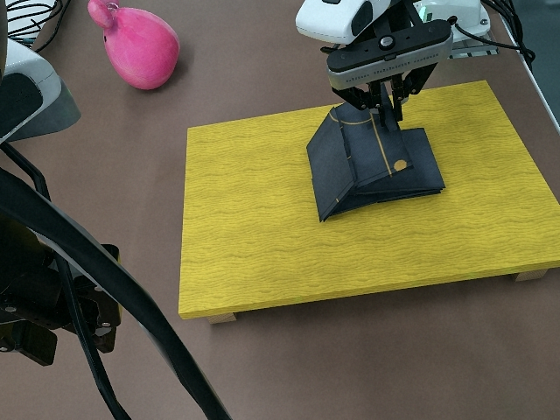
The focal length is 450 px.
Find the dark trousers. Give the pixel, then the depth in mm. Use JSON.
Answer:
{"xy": [353, 138], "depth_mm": 638}

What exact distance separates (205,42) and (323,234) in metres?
0.72

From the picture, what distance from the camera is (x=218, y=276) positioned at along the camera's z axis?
620mm

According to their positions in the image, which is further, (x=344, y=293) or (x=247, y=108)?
(x=247, y=108)

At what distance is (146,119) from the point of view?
3.231ft

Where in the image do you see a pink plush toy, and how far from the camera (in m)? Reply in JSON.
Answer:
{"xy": [146, 43], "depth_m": 0.965}

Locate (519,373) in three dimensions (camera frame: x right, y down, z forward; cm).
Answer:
(31.0, 21.1, 58.2)

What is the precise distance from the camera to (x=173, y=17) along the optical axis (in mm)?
1229

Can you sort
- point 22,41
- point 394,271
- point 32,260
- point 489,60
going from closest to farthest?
point 32,260, point 394,271, point 489,60, point 22,41

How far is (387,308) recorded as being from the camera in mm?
657

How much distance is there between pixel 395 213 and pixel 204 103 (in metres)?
0.54

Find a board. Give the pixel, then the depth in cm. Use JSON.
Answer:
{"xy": [381, 248], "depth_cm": 61.4}

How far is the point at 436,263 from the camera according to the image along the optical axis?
589mm

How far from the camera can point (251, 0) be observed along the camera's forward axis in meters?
1.23

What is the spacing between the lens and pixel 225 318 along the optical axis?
666 mm

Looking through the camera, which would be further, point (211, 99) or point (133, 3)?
point (133, 3)

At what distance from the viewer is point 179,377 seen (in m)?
0.09

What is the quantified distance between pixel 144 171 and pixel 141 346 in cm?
36.0

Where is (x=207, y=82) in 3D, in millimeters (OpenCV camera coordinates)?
(-166, -293, 1035)

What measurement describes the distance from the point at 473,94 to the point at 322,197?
0.34 m
